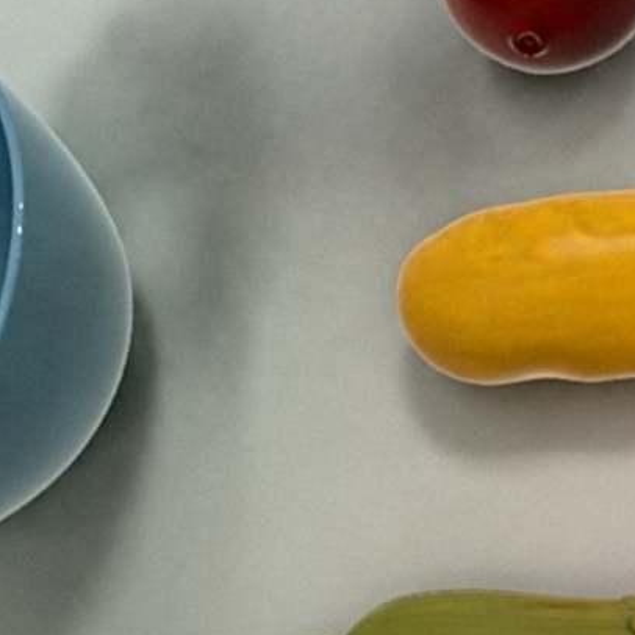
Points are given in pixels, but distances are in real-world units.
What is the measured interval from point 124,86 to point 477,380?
248mm

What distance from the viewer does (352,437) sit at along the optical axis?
10.17 inches

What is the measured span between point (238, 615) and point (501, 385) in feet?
0.429

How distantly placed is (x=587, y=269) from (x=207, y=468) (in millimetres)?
173

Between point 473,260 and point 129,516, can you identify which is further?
point 129,516

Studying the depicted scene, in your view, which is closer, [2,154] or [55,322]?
[55,322]

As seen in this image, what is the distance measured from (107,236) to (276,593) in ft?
0.474

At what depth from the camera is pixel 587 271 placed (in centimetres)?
17.8

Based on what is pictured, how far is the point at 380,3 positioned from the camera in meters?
0.305

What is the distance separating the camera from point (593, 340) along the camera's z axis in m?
0.182

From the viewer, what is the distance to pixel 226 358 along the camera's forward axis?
0.960 feet

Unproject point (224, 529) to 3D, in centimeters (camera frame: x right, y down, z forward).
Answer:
(-3.5, 8.3, 27.3)

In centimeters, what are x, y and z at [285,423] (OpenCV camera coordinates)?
(-1.2, 4.2, 27.3)

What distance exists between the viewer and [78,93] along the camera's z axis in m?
0.374

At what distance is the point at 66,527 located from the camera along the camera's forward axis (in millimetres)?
306

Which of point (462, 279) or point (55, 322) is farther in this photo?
point (55, 322)

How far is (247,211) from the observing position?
307 millimetres

